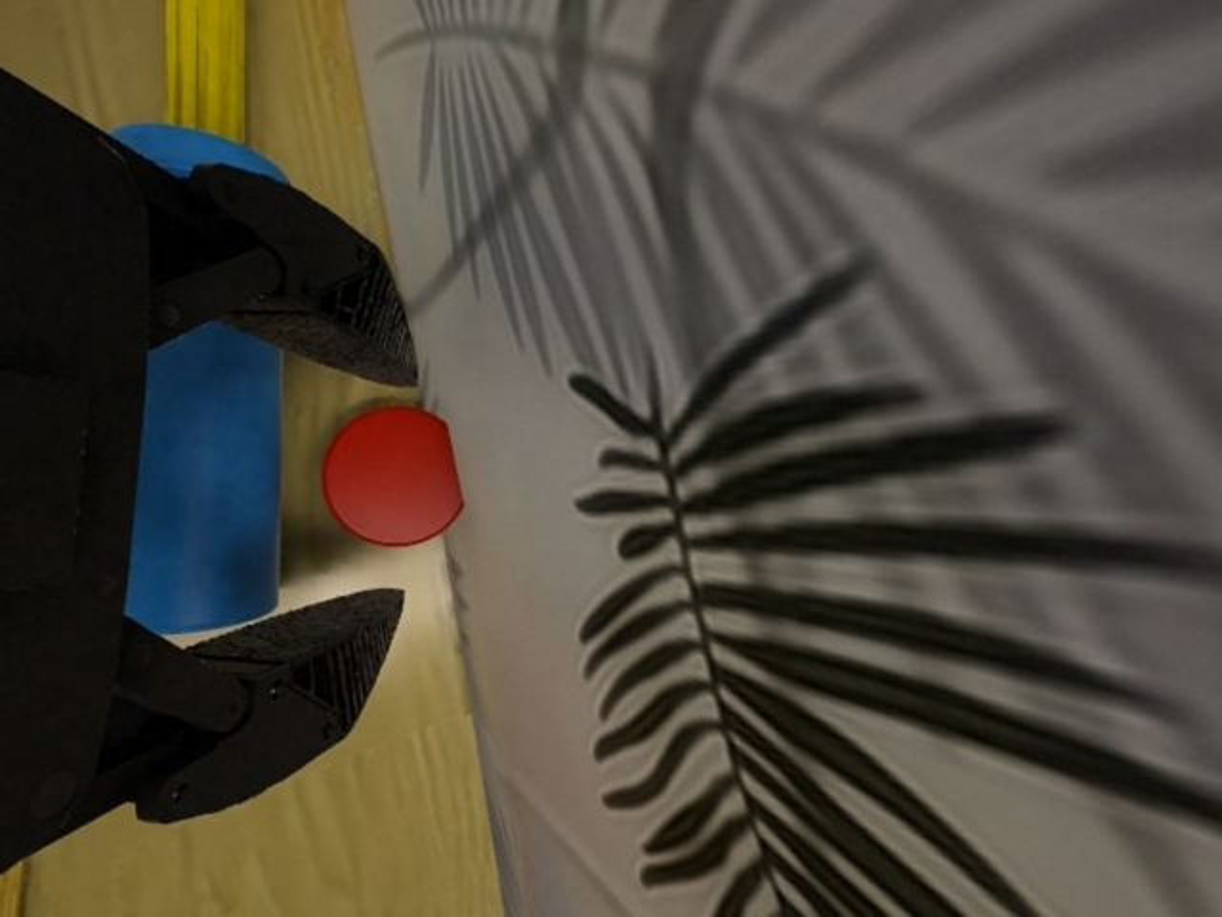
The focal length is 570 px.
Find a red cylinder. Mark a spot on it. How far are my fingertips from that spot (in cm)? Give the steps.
Where the fingertips would meet: pixel (407, 487), depth ≈ 19.9 cm
Red cylinder: pixel (380, 469), depth ≈ 21.6 cm
Forward = object depth − fingertip depth = 21.6 − 19.9 = 1.7 cm
Right of the fingertips ≈ -1.6 cm
Down from the fingertips ≈ -0.6 cm
Distance = √(forward² + right² + down²) = √(1.7² + (-1.6)² + (-0.6)²) = 2.4 cm
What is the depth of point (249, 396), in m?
0.192
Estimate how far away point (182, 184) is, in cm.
9.5
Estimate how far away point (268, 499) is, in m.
0.200
